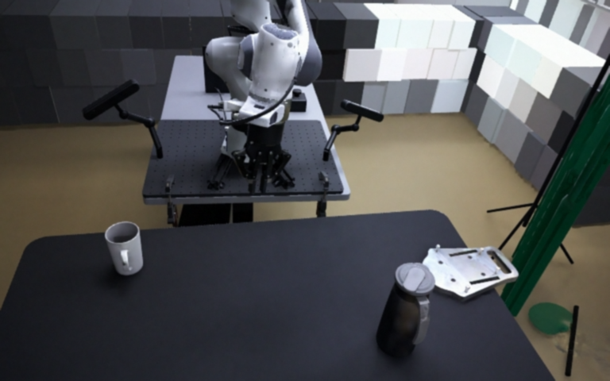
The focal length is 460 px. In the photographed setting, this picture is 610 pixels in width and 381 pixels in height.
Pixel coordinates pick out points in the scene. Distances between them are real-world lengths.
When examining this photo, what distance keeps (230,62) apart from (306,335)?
30.72 inches

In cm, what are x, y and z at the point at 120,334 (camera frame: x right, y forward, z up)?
(-44.1, 110.7, -34.4)

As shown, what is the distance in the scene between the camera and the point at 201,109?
1.941 metres

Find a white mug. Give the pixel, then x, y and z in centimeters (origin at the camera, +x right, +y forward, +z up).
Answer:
[124,250], at (-46.2, 118.7, -15.3)

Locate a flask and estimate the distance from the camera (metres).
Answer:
(391, 337), 1.075 metres

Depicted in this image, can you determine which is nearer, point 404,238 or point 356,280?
point 356,280

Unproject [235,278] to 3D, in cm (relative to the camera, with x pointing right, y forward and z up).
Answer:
(-19.1, 127.4, -24.1)

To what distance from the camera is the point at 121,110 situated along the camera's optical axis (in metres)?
1.333

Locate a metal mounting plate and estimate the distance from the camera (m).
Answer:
(473, 278), 1.314 m

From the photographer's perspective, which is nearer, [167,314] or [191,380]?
[191,380]

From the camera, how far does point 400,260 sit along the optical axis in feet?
4.517

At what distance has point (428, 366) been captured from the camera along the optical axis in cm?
110.2

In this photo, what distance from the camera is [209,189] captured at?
1.486 metres

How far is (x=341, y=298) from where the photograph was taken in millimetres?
1245

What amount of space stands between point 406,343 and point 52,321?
84.6cm

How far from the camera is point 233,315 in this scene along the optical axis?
3.857 feet

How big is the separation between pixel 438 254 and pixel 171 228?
805 mm

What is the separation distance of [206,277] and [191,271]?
0.050 metres

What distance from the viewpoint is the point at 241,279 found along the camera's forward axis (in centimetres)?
127.4

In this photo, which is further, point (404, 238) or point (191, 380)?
point (404, 238)
